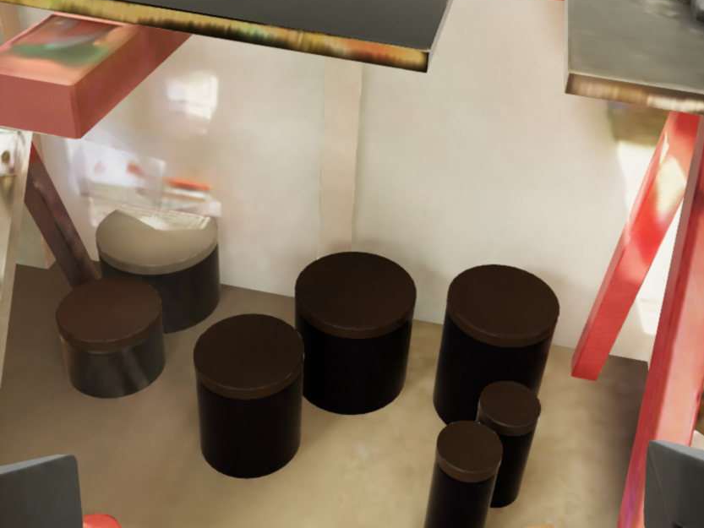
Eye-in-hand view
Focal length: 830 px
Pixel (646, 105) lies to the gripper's right.
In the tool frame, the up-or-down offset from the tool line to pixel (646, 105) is 0.032 m up.
